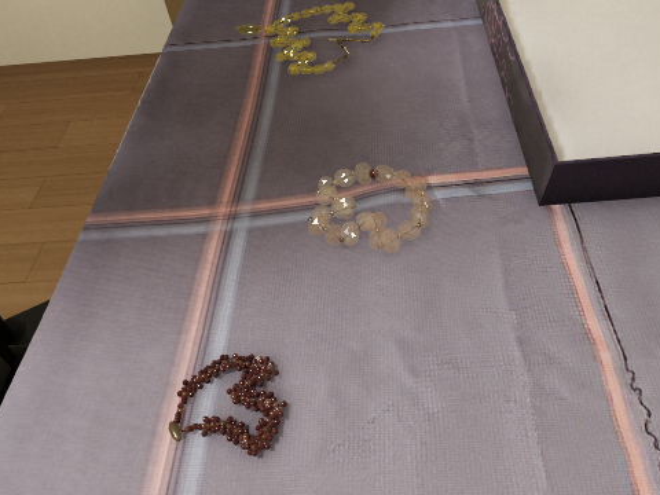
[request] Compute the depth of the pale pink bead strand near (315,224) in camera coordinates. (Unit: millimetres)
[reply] 313
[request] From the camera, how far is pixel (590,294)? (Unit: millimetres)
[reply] 271
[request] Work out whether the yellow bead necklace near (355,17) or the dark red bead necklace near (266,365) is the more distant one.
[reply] yellow bead necklace
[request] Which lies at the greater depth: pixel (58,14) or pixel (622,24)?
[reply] pixel (58,14)
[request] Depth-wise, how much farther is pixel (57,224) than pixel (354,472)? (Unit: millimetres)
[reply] 1326
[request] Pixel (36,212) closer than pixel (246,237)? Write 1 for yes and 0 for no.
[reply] 0
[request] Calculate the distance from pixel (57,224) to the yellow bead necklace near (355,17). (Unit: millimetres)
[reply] 1282
